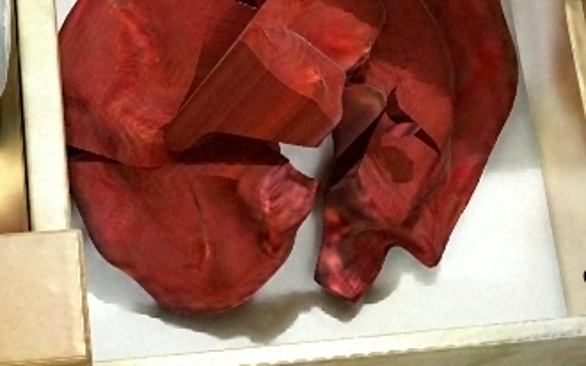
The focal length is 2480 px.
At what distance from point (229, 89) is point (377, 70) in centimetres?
11.5

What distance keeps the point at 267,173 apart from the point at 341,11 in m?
0.114

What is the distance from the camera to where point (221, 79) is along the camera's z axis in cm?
143.8

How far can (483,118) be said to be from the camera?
1.588 metres

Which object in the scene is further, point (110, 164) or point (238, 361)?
point (110, 164)

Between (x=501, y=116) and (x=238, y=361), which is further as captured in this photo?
(x=501, y=116)

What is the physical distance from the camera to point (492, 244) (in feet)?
5.184

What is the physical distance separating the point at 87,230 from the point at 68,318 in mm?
469

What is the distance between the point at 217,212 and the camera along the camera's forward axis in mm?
1484

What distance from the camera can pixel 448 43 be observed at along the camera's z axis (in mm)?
1582

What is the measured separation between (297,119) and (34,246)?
0.388 m

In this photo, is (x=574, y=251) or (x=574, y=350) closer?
(x=574, y=350)

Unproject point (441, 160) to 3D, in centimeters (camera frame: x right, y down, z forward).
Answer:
(9.2, -1.4, 154.0)

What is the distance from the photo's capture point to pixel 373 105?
1475 mm

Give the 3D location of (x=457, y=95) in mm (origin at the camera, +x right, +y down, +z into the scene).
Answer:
(105, -56, 1585)

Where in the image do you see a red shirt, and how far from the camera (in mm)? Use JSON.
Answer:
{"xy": [174, 79], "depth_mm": 1504}

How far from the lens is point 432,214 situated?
5.082ft

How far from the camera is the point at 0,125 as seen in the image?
3.896 ft
